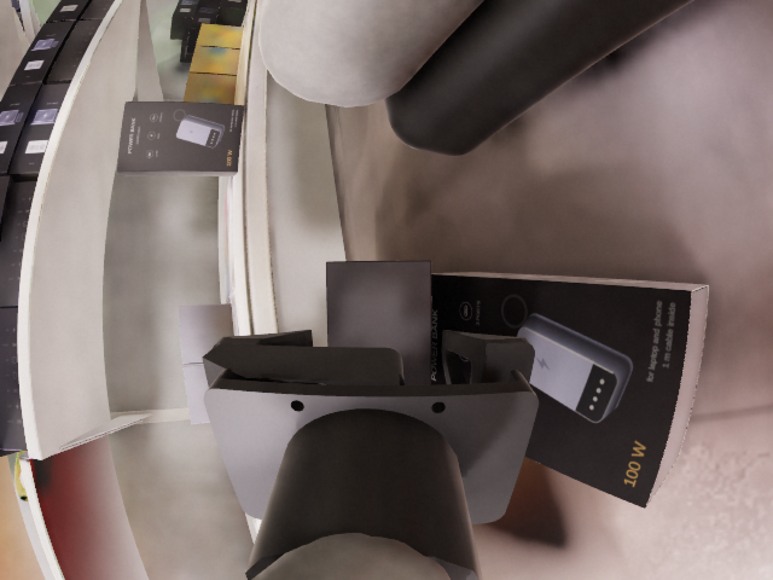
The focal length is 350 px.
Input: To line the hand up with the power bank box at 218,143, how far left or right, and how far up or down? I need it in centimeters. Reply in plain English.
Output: 23.0 cm to the left and 15.5 cm up in the gripper frame.
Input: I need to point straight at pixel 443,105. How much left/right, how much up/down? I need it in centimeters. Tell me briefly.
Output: Slide 3.5 cm to the right and 13.0 cm up.
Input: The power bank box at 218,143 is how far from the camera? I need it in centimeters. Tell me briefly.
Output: Estimated at 42.3 cm.
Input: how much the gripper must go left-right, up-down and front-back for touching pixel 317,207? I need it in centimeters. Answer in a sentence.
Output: Move the gripper 9.6 cm to the left, 5.2 cm up and 32.9 cm forward.
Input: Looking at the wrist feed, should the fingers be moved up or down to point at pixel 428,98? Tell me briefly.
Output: Up, in the image.
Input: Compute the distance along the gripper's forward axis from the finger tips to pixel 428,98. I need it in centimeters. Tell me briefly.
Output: 0.8 cm or so.
